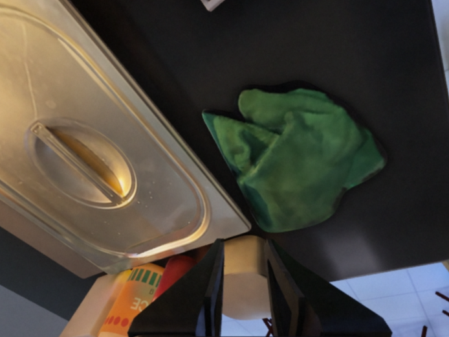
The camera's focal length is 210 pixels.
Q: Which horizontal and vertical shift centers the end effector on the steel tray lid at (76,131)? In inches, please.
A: About 7 in to the left and 2 in up.
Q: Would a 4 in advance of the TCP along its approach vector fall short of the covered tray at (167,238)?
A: Yes
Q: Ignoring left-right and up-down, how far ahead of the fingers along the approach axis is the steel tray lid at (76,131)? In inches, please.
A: Approximately 4 in.
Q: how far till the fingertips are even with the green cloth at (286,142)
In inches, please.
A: The green cloth is 3 in ahead.
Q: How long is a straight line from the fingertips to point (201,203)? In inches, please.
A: 5 in away.
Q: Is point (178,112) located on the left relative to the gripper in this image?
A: Yes
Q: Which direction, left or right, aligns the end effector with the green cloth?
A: Confirmed: right.
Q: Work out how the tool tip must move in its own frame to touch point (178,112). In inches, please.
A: Measured from the fingertips in the tool frame, point (178,112) lies 2 in to the left, 3 in up and 4 in forward.
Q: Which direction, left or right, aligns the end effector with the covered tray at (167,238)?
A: Left, judging by the image.
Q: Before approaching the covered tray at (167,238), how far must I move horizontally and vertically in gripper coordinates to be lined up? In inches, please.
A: The alignment correction needed for the covered tray at (167,238) in the tool frame is 4 in to the left and 4 in down.
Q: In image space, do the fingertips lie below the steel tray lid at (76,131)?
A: Yes.
